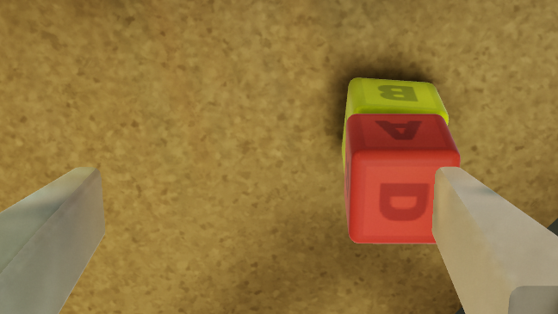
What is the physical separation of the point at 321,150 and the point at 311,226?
36 millimetres

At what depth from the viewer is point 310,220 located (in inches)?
12.46

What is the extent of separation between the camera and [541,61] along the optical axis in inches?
11.12

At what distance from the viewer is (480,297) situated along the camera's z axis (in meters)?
0.131

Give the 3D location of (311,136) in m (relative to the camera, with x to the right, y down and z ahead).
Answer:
(0.013, -0.008, 0.299)

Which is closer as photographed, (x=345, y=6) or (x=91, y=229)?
(x=91, y=229)

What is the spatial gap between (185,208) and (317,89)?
0.078 m

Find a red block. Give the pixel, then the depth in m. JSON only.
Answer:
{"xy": [384, 149], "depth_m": 0.228}

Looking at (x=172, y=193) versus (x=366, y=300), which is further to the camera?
(x=366, y=300)

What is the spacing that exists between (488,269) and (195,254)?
0.215 meters

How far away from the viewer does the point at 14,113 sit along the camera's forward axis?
29.9 centimetres

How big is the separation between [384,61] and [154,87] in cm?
9.1

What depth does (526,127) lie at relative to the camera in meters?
0.295

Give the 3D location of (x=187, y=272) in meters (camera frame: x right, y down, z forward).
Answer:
(-0.041, 0.051, 0.330)

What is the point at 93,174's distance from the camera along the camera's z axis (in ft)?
0.561

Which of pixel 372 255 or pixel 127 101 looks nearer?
pixel 127 101

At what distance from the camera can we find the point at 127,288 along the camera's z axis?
0.335 m

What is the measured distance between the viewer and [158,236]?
0.322m
